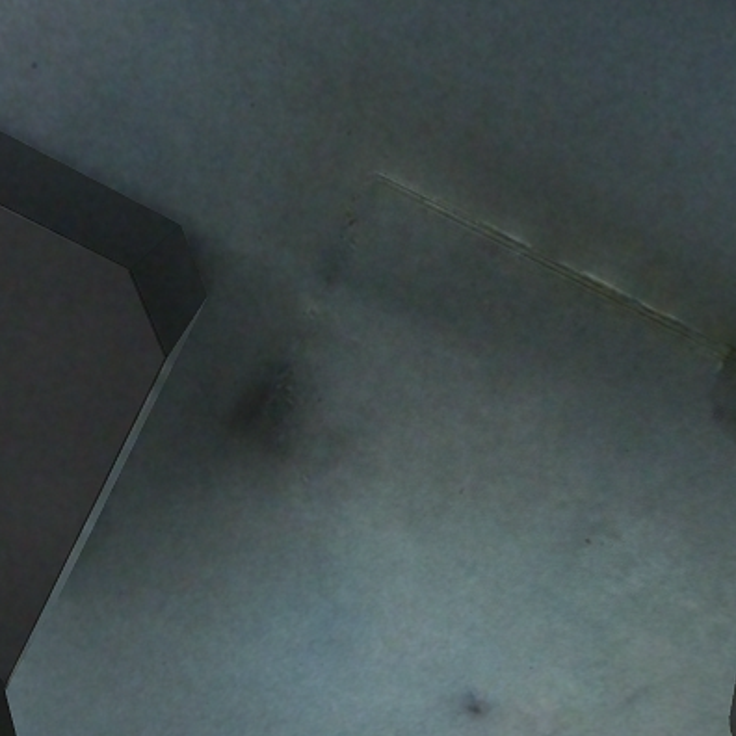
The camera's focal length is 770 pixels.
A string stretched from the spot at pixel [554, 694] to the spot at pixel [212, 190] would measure 901 mm.
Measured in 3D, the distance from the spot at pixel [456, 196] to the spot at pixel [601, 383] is 315 mm.
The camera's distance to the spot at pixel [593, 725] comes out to 1210 mm.
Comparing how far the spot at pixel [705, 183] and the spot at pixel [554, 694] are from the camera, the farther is the spot at pixel [554, 694].
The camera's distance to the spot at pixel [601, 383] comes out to 997 mm.
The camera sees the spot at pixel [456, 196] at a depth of 906 mm.
